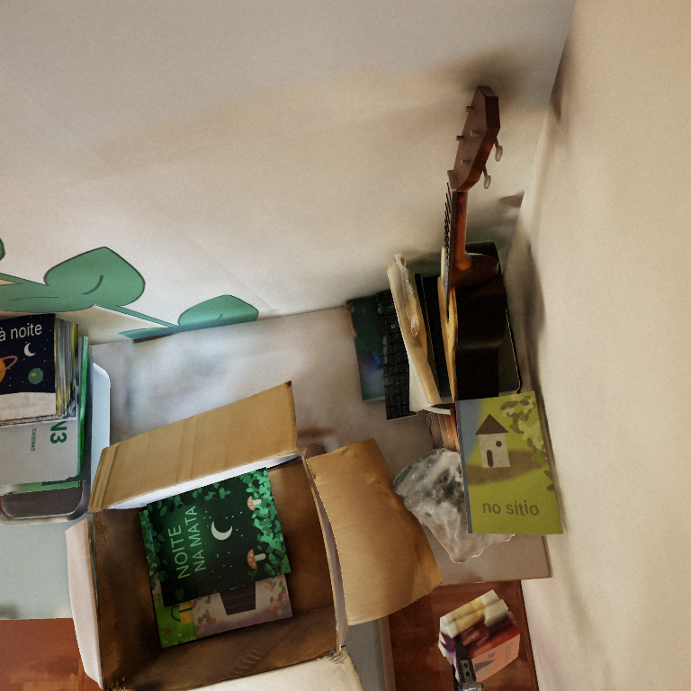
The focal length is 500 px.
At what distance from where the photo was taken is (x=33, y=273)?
797 millimetres

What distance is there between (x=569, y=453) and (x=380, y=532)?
0.34m

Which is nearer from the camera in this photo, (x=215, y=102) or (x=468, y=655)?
(x=215, y=102)

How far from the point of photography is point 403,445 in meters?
1.01

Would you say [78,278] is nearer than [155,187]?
No

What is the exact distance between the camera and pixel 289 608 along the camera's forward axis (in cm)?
95.3

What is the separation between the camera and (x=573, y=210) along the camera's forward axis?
487 millimetres

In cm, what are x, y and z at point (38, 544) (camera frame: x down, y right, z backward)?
(42.2, -65.1, -105.5)

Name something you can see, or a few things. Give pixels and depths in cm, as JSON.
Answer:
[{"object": "dark green books", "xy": [228, 536], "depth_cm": 100.2}, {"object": "small books", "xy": [477, 621], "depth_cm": 72.4}, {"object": "picture book", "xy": [244, 604], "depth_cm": 97.2}, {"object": "small guitar", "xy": [474, 267], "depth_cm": 66.4}]

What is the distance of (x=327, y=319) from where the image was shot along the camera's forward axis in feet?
3.61

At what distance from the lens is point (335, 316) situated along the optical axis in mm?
1097

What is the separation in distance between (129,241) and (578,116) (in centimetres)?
59.5

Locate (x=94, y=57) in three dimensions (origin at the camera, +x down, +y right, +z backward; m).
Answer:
(-0.240, -0.209, -0.415)

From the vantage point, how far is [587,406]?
1.751 ft

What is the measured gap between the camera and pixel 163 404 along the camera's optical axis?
1135 mm

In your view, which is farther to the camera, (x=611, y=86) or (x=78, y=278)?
(x=78, y=278)

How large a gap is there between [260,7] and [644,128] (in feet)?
0.96

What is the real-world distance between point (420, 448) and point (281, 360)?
0.35 metres
